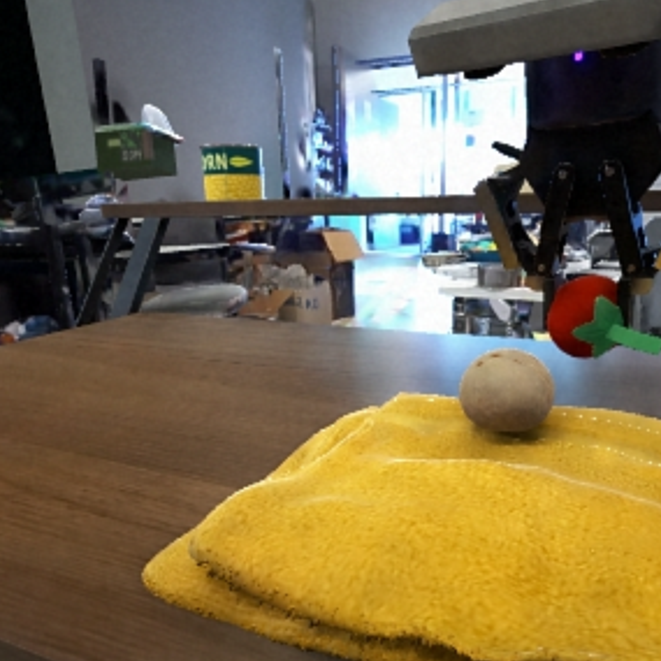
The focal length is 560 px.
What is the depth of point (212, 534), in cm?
18.2
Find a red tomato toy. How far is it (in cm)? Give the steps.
Pixel: (583, 318)
Endpoints: (606, 276), (606, 351)
Apparent size = 351 − 276 = 75 px
Physical size ≈ 4.7 cm
Distance = focal length × physical size ÷ apparent size = 560 × 4.7 ÷ 75 = 35.1 cm
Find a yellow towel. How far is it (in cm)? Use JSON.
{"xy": [560, 587], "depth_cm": 16.4}
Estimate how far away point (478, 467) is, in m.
0.208
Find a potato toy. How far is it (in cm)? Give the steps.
Pixel: (492, 383)
Endpoints: (459, 389), (553, 389)
Apparent size = 553 − 459 = 94 px
Physical size ≈ 4.1 cm
Distance = focal length × physical size ÷ apparent size = 560 × 4.1 ÷ 94 = 24.4 cm
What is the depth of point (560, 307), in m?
0.356
